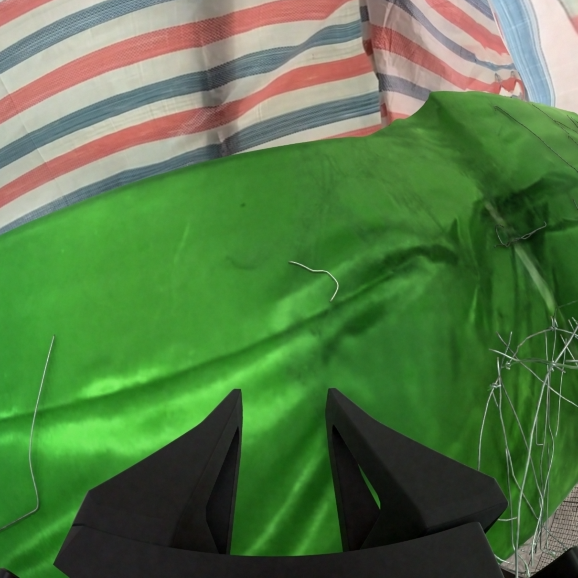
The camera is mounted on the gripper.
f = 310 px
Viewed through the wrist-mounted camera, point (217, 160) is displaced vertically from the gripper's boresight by 97 millimetres up.
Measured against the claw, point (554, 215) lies right.
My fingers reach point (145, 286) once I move 98 millimetres left, 5 millimetres up and 110 millimetres forward.
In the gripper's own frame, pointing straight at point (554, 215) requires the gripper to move up.
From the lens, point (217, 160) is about 278 millimetres away.
